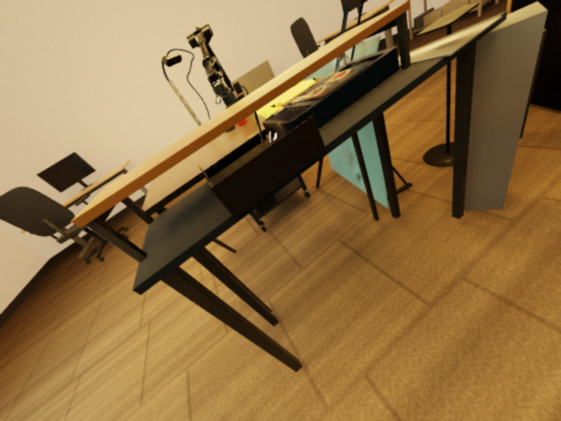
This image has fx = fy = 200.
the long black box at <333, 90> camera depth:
506 mm.
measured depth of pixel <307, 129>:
373 mm.
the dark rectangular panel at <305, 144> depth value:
383 mm.
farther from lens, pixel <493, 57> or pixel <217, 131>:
Pixel <493, 57>.
